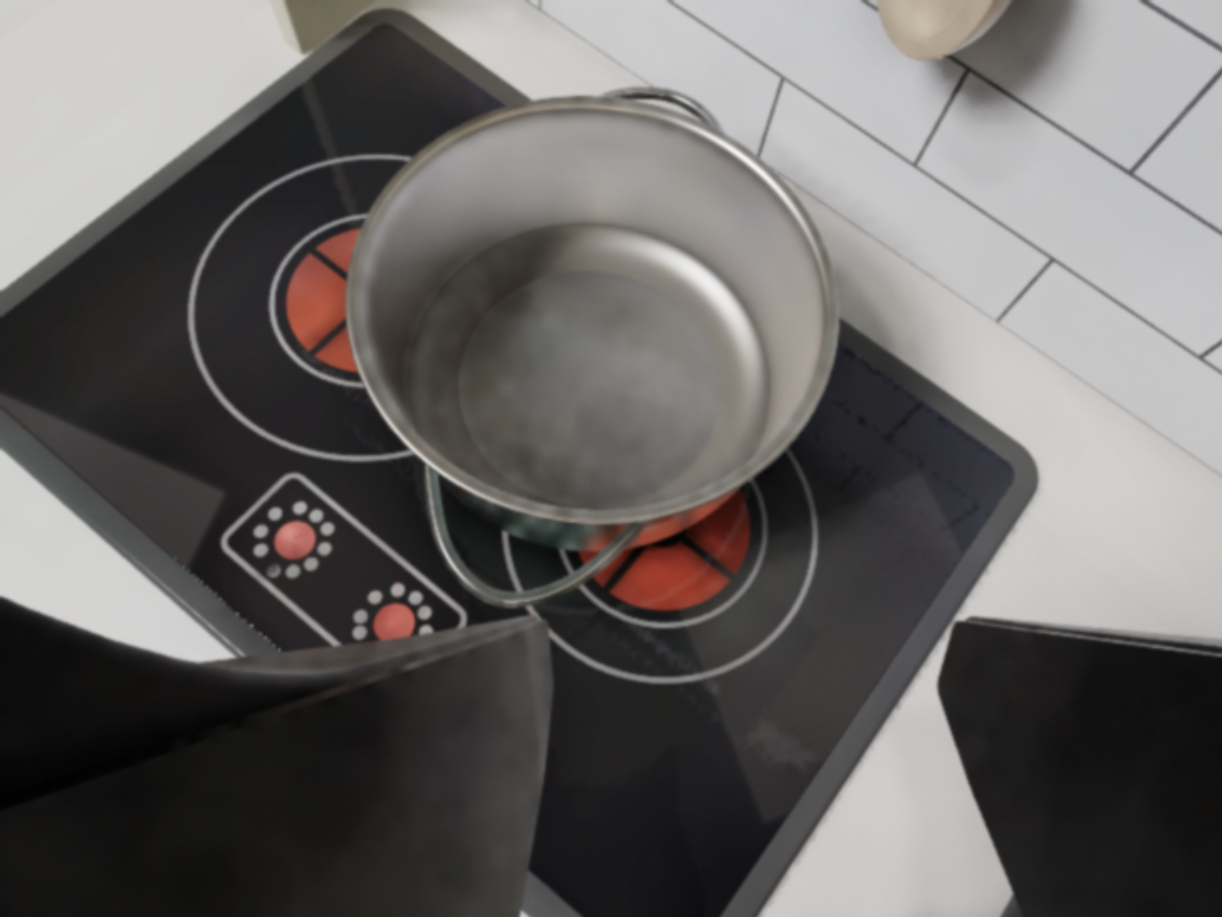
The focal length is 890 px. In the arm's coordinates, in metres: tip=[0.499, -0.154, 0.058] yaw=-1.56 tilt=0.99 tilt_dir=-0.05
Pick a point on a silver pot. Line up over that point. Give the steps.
Silver pot: at (553, 301)
Spot straight below the gripper: (645, 739)
Error right in the image ~ -0.030 m
Error up in the image ~ 0.130 m
Image right, in the arm's axes = (cos(yaw), sin(yaw)) = (cos(-1.56), sin(-1.56)) = (0.011, -1.000)
Image up, in the arm's axes = (-sin(yaw), cos(yaw)) = (1.000, 0.011)
Move = error right * image right + error up * image up = -0.030 * (0.011, -1.000) + 0.130 * (1.000, 0.011) = (0.130, 0.031) m
New position = tip + move = (0.499, -0.154) + (0.130, 0.031) = (0.629, -0.123) m
Length of the move = sqrt(0.130**2 + 0.031**2) = 0.134 m
Already lined up (within 0.02 m)? 0.134 >= 0.02, so no
